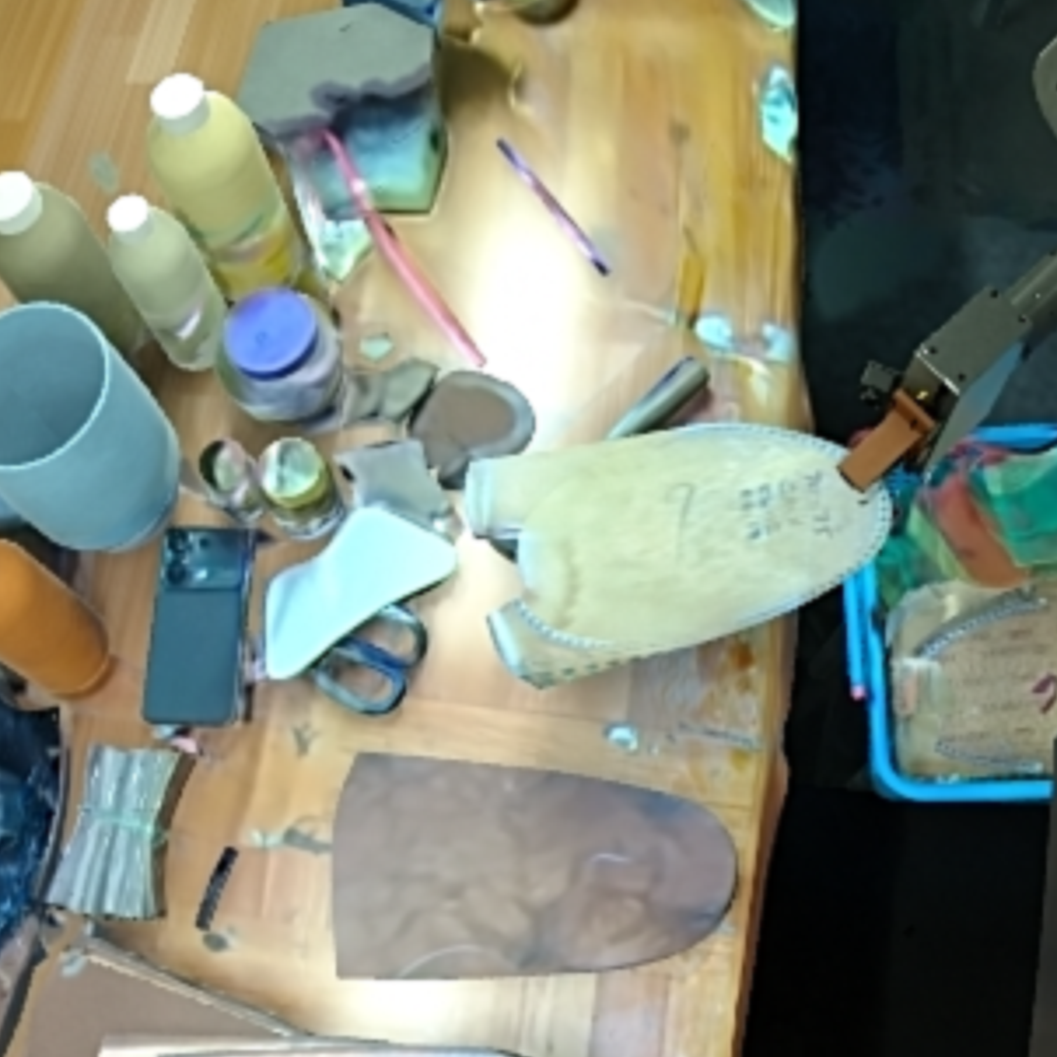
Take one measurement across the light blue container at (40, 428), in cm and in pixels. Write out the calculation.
Physical size ≈ 12.9 cm
Edge pixels: (3, 497), (132, 367)
Size in the image = √((132 − 3)² + (497 − 367)²) = 183 px
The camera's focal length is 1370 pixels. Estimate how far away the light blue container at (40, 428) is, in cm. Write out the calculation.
Distance = focal length × physical size ÷ size in the image = 1370 × 12.9 ÷ 183 = 96.6 cm
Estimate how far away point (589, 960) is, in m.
0.901
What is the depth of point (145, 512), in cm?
100.9
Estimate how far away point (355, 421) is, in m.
1.102
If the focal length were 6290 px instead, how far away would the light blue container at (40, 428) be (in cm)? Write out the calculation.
Distance = focal length × physical size ÷ size in the image = 6290 × 12.9 ÷ 183 = 443.4 cm
